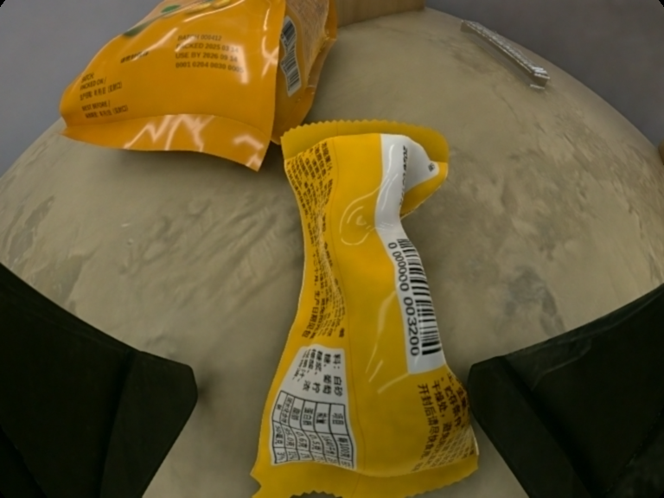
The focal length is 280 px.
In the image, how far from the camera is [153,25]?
81 mm

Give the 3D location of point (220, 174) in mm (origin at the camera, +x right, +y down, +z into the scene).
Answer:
(-53, -36, 126)

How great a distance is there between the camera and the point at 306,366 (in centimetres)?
6.2

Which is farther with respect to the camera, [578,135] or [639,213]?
[578,135]

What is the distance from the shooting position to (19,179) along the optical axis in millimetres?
149

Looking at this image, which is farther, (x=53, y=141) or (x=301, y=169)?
(x=53, y=141)

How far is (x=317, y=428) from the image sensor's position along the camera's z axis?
5.3 cm

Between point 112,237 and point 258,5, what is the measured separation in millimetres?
126

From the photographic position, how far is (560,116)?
16.0 cm

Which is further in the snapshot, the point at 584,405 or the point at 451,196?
the point at 451,196

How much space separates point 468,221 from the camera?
110 millimetres

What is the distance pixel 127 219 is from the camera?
11.5 cm

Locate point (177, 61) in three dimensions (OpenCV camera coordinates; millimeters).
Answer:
(-63, -76, 85)

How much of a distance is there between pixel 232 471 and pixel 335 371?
58 millimetres

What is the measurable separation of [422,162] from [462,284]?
0.050 m

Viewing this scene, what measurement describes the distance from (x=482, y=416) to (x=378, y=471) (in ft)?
0.110

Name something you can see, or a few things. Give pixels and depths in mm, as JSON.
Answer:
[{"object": "long narrow bar", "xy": [511, 54], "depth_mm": 179}]

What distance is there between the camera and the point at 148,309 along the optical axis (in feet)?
0.308
